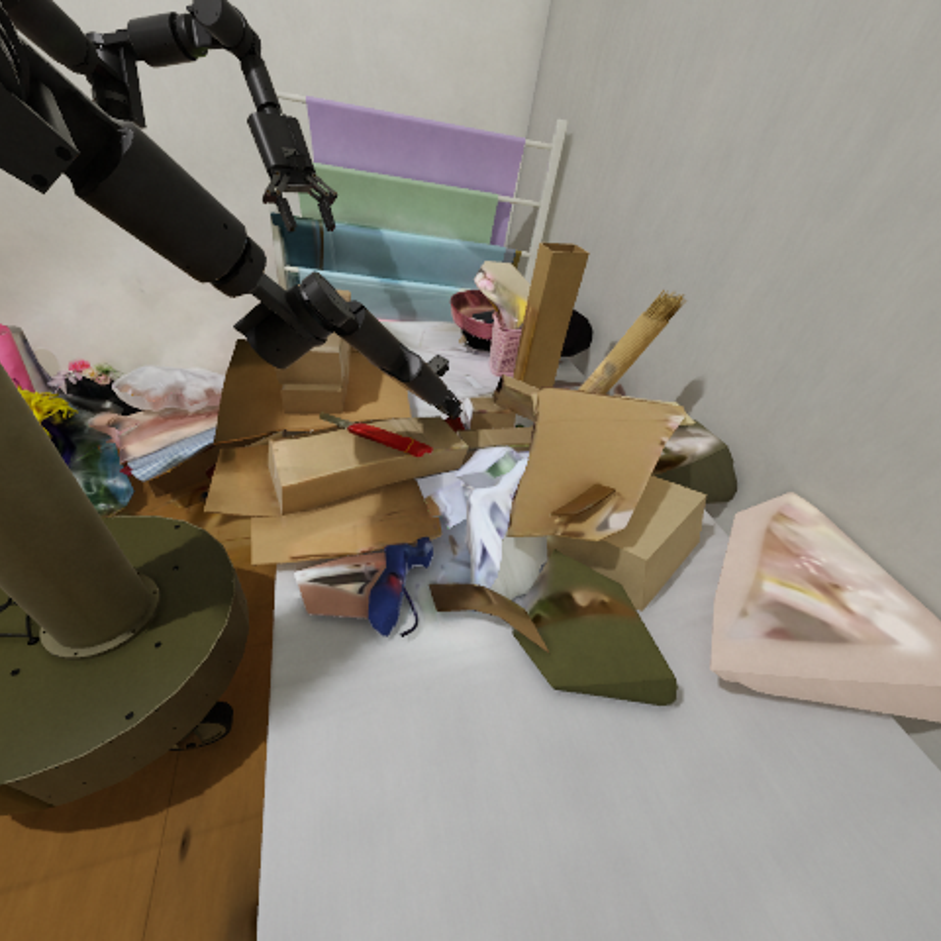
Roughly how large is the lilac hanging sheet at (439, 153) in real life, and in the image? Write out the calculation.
Real size: about 58.0 cm
Opposite edges: (310, 128), (519, 169)
Size in pixels = sqrt((519 - 310)^2 + (169 - 128)^2) = 213 px
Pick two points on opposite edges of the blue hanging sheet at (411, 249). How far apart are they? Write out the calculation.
Real size: about 14.2 cm
Opposite edges: (407, 280), (414, 233)
Size in pixels = sqrt((414 - 407)^2 + (280 - 233)^2) = 48 px
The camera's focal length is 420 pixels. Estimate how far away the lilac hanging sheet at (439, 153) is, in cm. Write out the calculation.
Depth = focal length * real size / size in pixels = 420 * 58.0 / 213 = 114.4 cm
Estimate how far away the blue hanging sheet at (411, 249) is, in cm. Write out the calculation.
Depth = focal length * real size / size in pixels = 420 * 14.2 / 48 = 124.2 cm
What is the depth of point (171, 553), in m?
0.991
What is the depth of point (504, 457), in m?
0.634
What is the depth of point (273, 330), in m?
0.440
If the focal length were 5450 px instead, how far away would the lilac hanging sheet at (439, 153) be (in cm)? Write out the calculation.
Depth = focal length * real size / size in pixels = 5450 * 58.0 / 213 = 1484.0 cm
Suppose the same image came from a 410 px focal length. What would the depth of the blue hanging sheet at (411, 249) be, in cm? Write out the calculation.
Depth = focal length * real size / size in pixels = 410 * 14.2 / 48 = 121.3 cm
